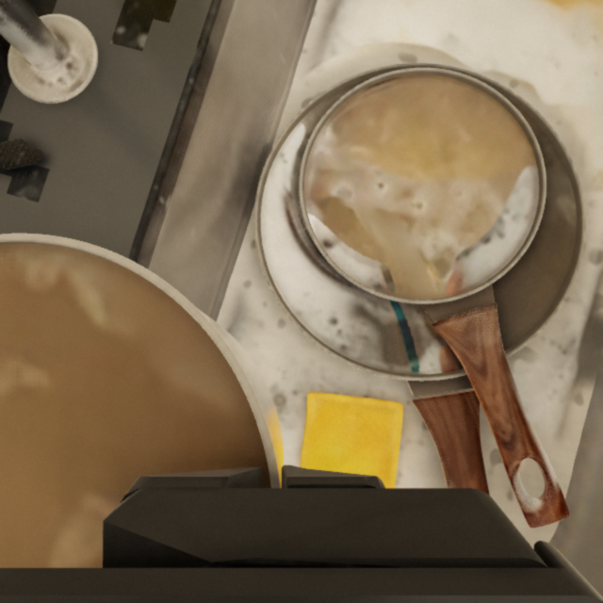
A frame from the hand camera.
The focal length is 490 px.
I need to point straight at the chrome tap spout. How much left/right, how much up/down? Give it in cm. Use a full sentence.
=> Centering the claw on the chrome tap spout means moving it 12.9 cm left and 18.7 cm up.
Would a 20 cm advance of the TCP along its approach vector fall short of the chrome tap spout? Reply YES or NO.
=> NO
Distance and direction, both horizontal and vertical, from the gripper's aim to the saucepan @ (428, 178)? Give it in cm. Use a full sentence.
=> Relative to where the gripper currently aims, the saucepan @ (428, 178) lies 10.8 cm right and 14.2 cm up.
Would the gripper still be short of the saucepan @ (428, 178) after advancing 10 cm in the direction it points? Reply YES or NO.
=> YES
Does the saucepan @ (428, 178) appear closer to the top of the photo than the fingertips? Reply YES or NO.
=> YES.
